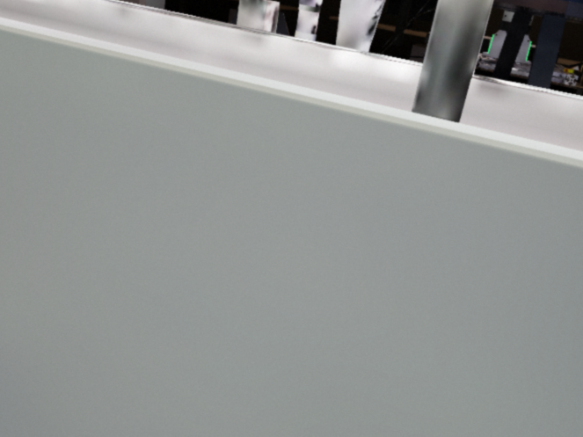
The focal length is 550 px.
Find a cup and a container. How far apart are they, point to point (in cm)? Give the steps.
Cup: pixel (367, 8), depth ≈ 82.3 cm
Container: pixel (311, 3), depth ≈ 85.8 cm
Offset across the image ≈ 8.4 cm
Depth offset = 85.8 - 82.3 = 3.5 cm
Total distance = √(offset across the image² + depth offset²) = √(8.4² + 3.5²) = 9.1 cm
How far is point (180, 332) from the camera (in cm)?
78.6
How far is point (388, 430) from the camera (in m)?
0.717
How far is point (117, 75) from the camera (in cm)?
70.7
